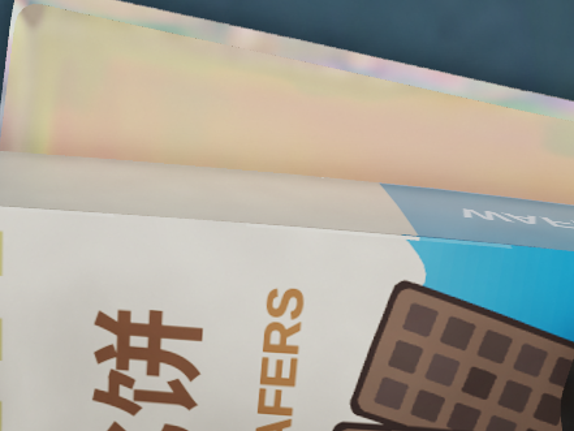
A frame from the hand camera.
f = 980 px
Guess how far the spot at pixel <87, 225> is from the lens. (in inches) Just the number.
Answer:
6.5
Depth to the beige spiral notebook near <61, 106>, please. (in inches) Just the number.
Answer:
8.0
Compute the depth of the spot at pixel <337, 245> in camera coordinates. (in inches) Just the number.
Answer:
6.6
